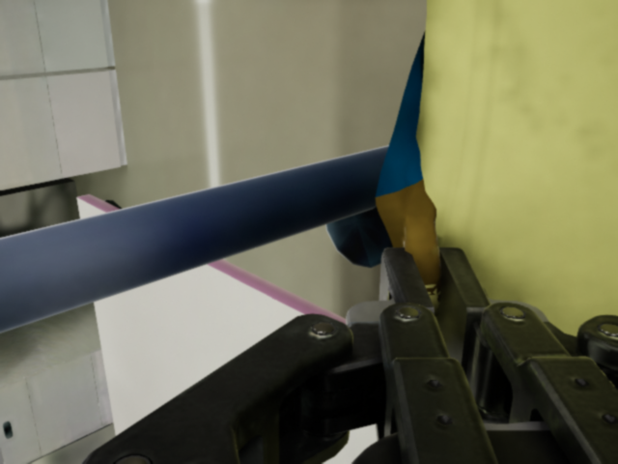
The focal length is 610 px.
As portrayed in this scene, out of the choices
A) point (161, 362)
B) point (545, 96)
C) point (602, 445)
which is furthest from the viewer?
point (161, 362)

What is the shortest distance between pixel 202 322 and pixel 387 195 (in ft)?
2.426

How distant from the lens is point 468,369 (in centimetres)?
13.8

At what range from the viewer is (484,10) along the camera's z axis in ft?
0.500

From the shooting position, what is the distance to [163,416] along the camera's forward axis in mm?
95

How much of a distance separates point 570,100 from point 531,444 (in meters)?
0.087

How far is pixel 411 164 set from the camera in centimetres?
16.9

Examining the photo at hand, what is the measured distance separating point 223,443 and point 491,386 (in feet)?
0.209

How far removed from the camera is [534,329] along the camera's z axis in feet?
0.394

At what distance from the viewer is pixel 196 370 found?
3.035ft

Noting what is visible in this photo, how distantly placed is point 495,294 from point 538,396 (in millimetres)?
70

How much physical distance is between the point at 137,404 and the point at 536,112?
3.672ft

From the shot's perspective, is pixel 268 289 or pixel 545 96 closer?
pixel 545 96

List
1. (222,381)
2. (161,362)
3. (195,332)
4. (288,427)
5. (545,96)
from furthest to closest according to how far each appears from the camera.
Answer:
(161,362)
(195,332)
(545,96)
(288,427)
(222,381)

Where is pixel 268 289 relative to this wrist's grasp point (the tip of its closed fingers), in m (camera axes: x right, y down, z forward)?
(-0.080, 0.057, 0.574)

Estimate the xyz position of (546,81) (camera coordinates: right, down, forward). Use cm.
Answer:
(5.7, -3.6, 14.8)

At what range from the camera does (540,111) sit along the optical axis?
150mm

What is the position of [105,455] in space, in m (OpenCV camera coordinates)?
(-0.029, 0.032, 0.087)

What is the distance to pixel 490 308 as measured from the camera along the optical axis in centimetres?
12.8

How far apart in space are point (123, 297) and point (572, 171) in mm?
1003

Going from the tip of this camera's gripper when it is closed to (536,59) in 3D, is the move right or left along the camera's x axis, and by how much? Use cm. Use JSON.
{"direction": "right", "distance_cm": 2.4}

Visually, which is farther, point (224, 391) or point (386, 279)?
point (386, 279)

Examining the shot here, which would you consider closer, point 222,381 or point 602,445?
point 602,445

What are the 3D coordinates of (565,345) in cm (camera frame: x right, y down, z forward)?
(5.3, 2.3, 12.6)

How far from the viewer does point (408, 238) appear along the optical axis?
0.164 m

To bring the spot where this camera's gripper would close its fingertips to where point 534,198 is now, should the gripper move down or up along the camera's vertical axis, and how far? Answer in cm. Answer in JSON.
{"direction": "up", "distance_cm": 2.2}

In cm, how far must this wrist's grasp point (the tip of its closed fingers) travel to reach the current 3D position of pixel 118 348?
106.7
